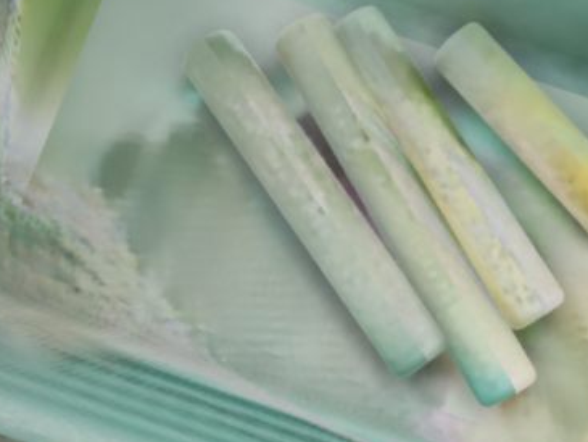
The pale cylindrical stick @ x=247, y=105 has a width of 0.9 in.
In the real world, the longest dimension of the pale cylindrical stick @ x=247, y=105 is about 5.7 in.
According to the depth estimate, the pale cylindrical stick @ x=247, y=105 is 17.9 in from the camera.
